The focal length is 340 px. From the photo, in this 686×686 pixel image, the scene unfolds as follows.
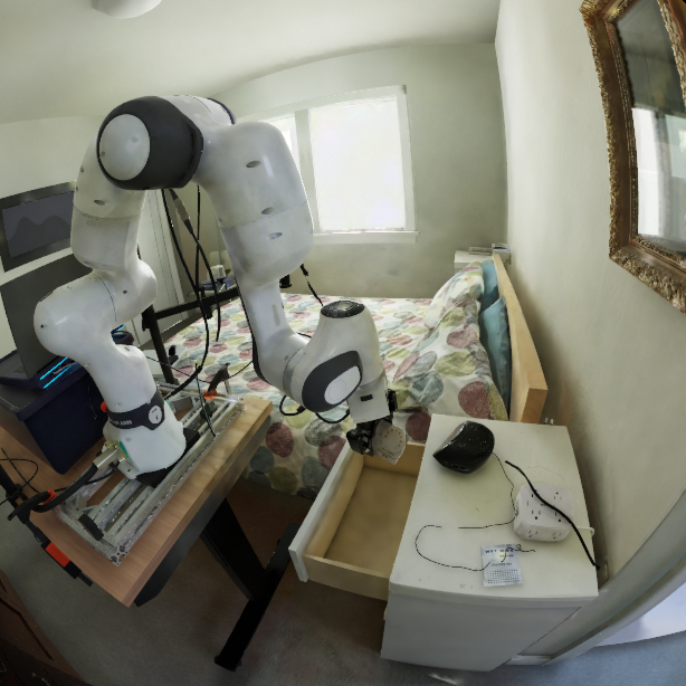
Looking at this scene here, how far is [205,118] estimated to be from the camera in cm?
28.6

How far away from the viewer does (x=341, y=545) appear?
66.5cm

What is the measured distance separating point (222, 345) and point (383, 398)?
4.878 feet

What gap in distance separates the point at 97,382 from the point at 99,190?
1.104 feet

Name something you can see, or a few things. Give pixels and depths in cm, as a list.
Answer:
- black alarm clock (477, 439): 63.7 cm
- white power strip (545, 520): 43.9 cm

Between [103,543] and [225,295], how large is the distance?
59.8 centimetres

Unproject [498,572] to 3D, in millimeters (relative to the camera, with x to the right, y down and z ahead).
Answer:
(247, 360, 405)

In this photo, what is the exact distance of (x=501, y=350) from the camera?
1110mm

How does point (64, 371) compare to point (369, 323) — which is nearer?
point (369, 323)

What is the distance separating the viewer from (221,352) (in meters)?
1.746

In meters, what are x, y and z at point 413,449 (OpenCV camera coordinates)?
(0.181, 0.271, 0.815)

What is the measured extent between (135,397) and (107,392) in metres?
0.054

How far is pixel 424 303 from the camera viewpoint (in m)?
2.147

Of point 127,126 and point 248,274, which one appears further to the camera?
point 248,274

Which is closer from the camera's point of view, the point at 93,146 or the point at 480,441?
the point at 93,146

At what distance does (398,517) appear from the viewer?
0.727 metres

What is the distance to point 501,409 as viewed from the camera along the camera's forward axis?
0.854 metres

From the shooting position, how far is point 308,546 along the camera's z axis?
561 millimetres
